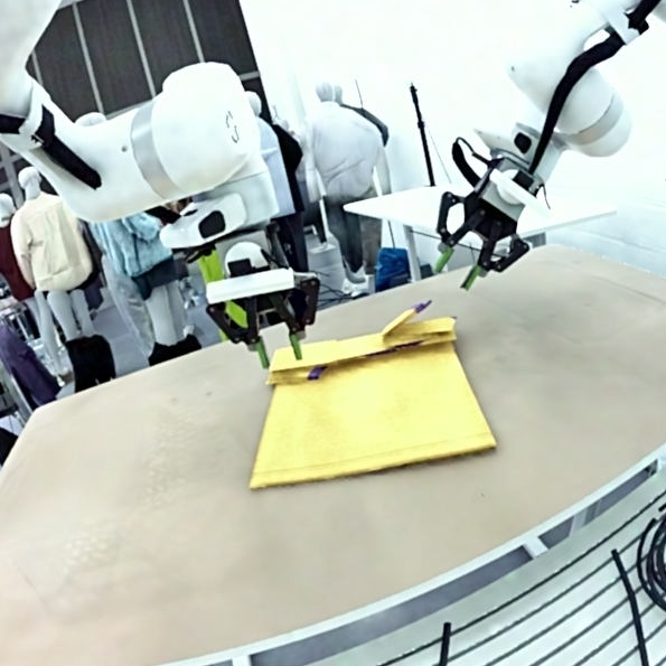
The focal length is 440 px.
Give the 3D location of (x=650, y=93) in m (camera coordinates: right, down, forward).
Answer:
(1.299, -0.997, 1.311)

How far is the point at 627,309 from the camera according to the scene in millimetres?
593

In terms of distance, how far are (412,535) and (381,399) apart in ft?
0.66

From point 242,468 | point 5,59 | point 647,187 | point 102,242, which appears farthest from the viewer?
point 102,242

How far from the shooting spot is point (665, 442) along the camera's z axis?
33.9cm

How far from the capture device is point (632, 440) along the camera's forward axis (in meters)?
0.36

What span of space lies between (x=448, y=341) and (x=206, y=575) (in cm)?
43.0

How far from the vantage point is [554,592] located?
36.0 cm

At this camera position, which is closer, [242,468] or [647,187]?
[242,468]

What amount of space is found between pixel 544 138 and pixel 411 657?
55.9 centimetres

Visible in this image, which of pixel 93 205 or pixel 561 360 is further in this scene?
pixel 561 360

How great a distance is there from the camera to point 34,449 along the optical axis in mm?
581

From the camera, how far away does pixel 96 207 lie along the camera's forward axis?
13.83 inches

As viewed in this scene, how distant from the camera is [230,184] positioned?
415 millimetres

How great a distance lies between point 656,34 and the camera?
1.14m

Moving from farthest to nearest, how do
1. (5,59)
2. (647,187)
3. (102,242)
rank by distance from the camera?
(102,242)
(647,187)
(5,59)

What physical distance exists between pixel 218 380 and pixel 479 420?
402mm

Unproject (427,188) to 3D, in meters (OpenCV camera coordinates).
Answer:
(0.492, -0.754, 2.205)

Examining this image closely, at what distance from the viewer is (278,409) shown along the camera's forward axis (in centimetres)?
54.3

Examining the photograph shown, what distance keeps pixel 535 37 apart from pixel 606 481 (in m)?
0.45

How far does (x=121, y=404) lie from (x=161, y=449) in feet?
0.64

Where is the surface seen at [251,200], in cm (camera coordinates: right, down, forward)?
(-8.1, -13.4, 43.0)

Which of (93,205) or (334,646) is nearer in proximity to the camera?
(93,205)
